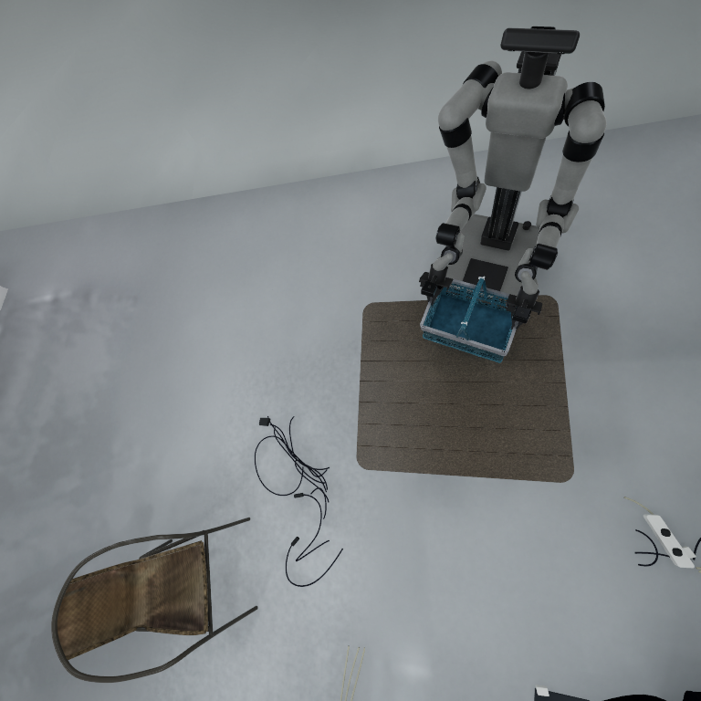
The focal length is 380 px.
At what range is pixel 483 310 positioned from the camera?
140.6 centimetres

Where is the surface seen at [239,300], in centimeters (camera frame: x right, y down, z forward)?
(-76.3, -34.2, 258.4)

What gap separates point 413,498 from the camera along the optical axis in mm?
1989

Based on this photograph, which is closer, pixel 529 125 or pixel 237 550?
pixel 529 125

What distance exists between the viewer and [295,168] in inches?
109.32

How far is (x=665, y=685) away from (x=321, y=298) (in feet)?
8.03

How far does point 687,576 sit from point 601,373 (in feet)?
3.06

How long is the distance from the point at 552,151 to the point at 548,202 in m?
1.45

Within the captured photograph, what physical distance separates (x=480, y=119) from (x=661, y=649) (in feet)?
9.82

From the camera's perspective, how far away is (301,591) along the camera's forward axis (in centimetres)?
200.0

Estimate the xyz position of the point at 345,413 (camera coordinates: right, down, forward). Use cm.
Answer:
(-2.9, 37.1, 219.7)

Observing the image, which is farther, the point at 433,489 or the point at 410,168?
the point at 410,168

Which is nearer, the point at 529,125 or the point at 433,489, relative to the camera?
the point at 529,125

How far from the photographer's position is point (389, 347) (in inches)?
60.74

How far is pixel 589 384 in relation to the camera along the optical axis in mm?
1932

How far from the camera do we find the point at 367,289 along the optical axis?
2.37 meters

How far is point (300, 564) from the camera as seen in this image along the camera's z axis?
2037 millimetres

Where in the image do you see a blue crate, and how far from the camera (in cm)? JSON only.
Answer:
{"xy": [464, 314], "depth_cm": 142.0}
